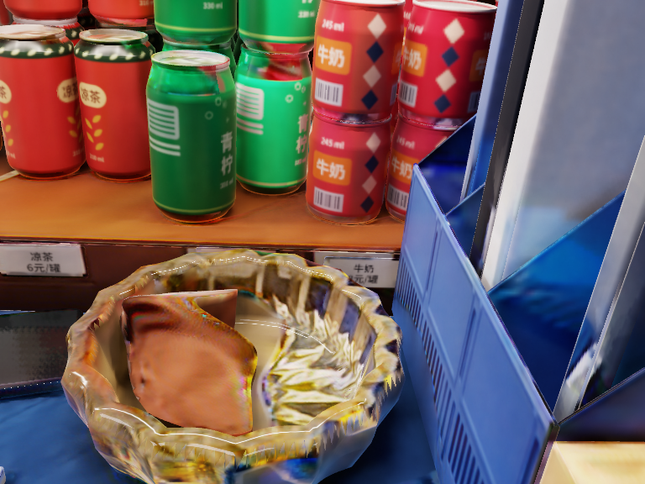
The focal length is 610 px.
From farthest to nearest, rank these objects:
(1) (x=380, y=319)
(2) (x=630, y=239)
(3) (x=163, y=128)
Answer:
(3) (x=163, y=128) → (1) (x=380, y=319) → (2) (x=630, y=239)

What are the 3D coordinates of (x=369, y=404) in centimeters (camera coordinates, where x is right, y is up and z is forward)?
(2.3, -8.1, 30.4)

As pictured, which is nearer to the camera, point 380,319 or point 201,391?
point 201,391

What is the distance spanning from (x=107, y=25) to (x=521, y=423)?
1.601 feet

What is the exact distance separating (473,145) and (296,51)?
178 millimetres

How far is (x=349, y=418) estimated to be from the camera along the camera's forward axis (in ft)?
0.973

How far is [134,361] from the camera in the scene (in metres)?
0.352

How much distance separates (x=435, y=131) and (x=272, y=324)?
19.0 centimetres

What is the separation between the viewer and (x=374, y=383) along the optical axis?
319mm

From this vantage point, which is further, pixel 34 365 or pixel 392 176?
pixel 392 176

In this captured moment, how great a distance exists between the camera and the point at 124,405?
0.292 metres

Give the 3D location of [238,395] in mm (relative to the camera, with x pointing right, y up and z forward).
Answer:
(-49, -89, 356)

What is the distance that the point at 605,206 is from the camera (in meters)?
0.256

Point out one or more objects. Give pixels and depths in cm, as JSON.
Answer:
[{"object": "milk can", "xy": [339, 160], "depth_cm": 46.5}, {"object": "brown cloth", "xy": [184, 376], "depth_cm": 35.2}, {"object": "green can", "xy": [182, 193], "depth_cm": 45.8}]

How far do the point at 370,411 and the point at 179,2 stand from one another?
0.339m

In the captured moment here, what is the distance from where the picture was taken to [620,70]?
0.772 feet

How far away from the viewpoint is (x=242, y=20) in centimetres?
47.6

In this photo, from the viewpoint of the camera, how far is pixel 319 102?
45.8cm
